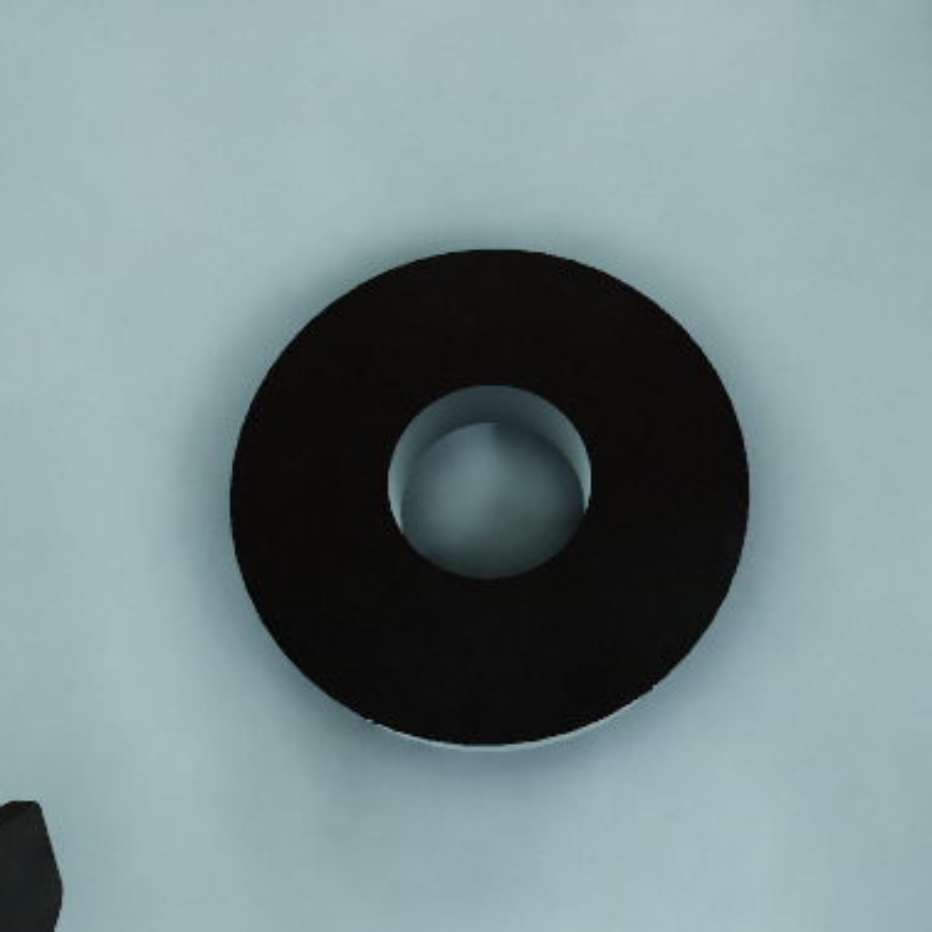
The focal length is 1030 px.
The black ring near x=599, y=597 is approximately 8 cm in width.
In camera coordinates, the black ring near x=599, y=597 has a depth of 16 cm.
